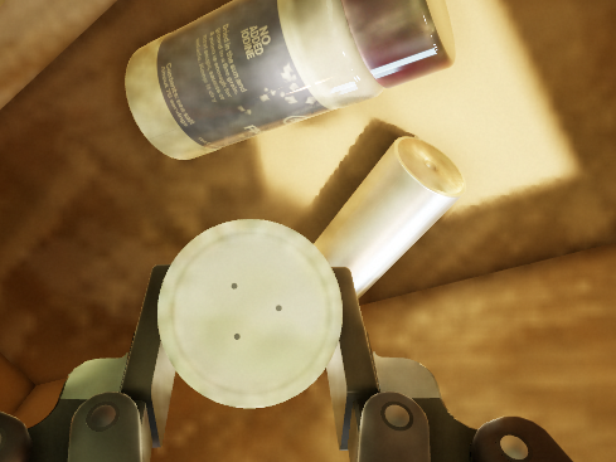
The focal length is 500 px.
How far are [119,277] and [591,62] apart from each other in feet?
0.840

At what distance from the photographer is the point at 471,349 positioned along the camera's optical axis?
20.0 cm

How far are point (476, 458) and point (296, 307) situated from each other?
41 millimetres

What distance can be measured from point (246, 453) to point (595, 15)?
0.207m

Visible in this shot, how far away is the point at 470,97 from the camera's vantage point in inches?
7.15

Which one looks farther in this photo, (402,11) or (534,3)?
(534,3)

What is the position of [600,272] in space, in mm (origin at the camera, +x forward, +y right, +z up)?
(196, 105, -14)

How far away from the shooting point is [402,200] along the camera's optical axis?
0.179 meters

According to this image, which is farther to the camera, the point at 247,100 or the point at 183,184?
the point at 183,184

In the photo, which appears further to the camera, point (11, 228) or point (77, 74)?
point (11, 228)

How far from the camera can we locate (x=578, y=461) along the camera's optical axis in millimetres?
150

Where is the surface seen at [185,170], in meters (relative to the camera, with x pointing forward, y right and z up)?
(0.234, -0.059, 0.029)

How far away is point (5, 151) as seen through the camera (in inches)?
10.12

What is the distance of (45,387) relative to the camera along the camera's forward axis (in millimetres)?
405

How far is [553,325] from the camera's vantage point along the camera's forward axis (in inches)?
7.44

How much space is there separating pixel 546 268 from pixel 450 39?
0.107 metres

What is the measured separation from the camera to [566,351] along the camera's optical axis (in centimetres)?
17.8
